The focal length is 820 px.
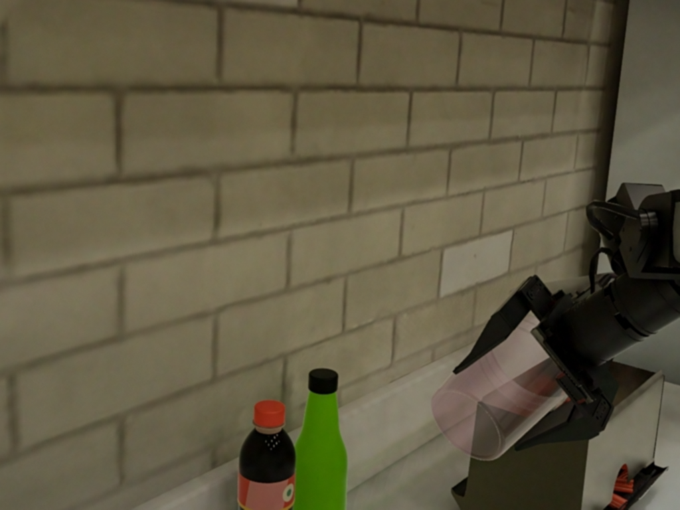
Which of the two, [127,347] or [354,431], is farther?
[354,431]

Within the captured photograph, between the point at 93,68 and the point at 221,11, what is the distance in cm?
14.3

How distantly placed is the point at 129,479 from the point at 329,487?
8.01 inches

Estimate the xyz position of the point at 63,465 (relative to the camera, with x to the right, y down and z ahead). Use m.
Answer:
(-0.230, 0.175, 0.681)

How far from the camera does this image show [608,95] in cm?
148.5

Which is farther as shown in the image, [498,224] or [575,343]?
[498,224]

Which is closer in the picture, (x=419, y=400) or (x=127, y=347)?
(x=127, y=347)

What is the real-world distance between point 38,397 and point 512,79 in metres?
0.806

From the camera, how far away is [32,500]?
663 millimetres

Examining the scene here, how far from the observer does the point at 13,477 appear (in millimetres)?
645

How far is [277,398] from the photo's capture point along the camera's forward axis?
0.890 m

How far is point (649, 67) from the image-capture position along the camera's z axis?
1387mm

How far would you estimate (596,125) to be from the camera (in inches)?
57.73

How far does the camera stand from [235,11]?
28.93 inches

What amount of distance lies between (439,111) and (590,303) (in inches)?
15.75

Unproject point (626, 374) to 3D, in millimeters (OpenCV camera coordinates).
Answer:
(362, 151, 1035)

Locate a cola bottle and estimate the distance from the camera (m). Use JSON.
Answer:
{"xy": [275, 467], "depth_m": 0.761}

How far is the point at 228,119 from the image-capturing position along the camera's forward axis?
75.4 centimetres
